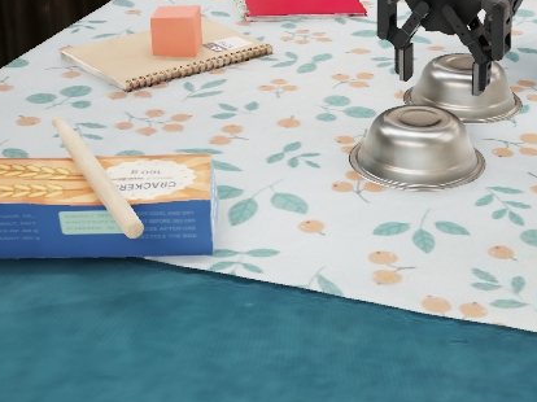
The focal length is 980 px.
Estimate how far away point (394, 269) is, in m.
0.773
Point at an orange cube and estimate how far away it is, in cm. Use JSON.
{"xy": [170, 34], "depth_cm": 115.0}
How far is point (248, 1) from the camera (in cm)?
137.3
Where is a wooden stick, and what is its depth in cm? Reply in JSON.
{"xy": [119, 212], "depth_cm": 71.7}
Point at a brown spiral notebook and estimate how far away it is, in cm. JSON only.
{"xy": [131, 73], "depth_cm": 111.0}
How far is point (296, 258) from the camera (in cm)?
78.2
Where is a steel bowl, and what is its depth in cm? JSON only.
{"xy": [435, 141], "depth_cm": 89.8}
